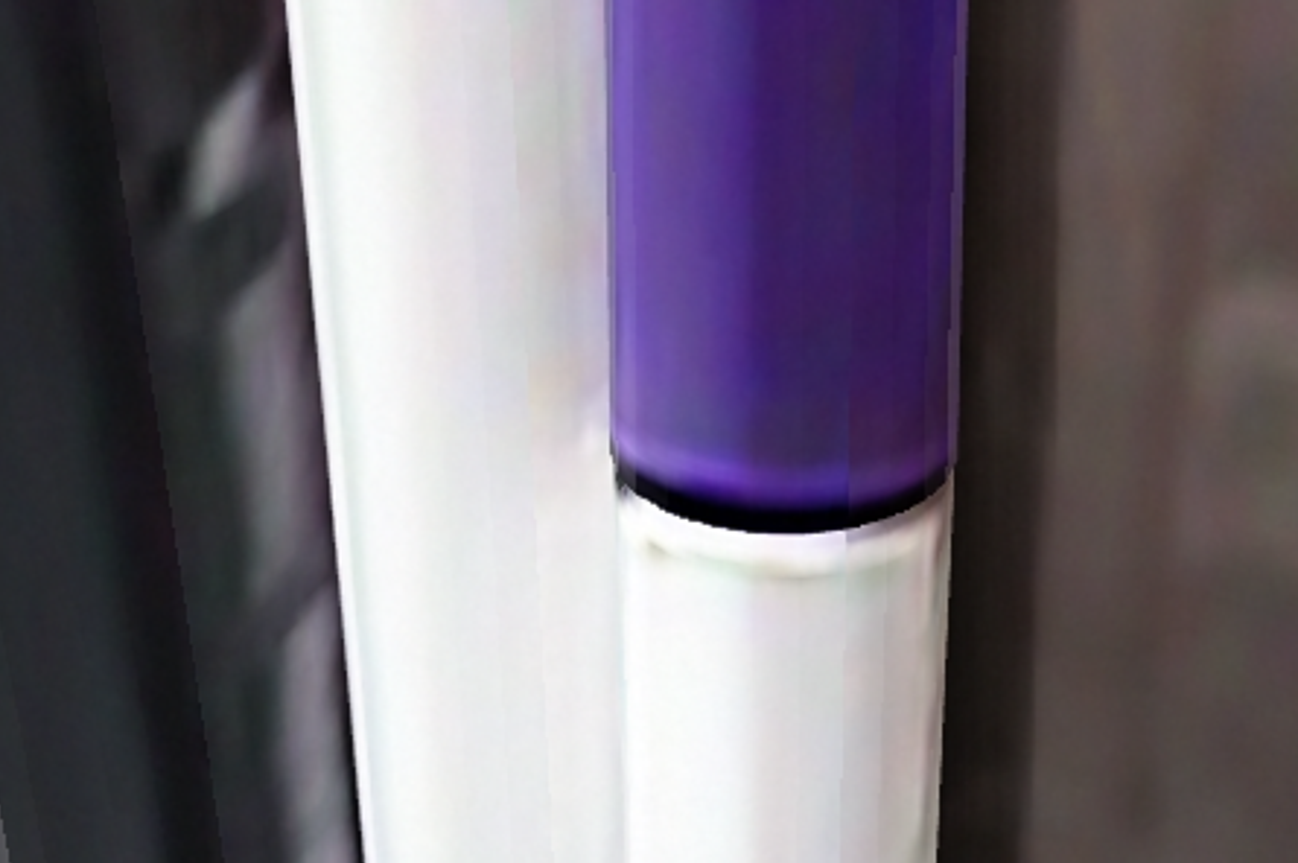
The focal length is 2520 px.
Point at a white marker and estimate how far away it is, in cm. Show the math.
Position in the image: (783, 806)
Edges: (622, 771), (938, 771)
Size in pixels = 938 - 622 = 316 px
True size ~ 1.2 cm
Distance = focal length * true size / size in pixels = 2520 * 1.2 / 316 = 9.6 cm
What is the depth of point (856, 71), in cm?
8.1
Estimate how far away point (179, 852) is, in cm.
10.5
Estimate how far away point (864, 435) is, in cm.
8.7
